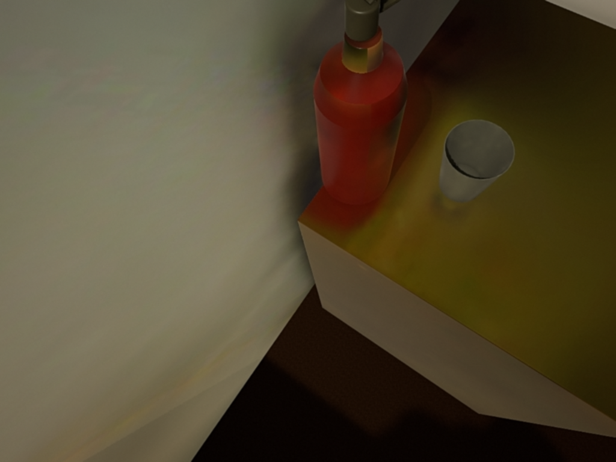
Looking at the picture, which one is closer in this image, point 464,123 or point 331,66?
point 331,66

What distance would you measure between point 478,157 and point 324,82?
0.242 metres

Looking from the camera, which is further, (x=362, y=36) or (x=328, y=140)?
(x=328, y=140)

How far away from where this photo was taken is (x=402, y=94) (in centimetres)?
37.1

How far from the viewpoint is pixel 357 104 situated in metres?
0.357

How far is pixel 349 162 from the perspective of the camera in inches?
17.10

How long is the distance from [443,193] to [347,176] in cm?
13.6

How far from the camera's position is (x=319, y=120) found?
0.405 m

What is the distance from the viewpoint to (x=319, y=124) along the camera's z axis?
41.1 centimetres

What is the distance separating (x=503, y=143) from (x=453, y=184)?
0.066 metres

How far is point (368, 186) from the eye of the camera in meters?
0.487

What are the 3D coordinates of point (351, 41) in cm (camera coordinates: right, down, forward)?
(3.2, -13.8, 32.8)

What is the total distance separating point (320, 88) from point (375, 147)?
7.5 centimetres

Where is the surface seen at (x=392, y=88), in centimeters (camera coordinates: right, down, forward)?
(6.7, -11.3, 35.7)

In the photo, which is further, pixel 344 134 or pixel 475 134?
pixel 475 134

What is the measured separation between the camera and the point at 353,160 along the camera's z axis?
1.408 ft

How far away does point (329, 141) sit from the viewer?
417mm
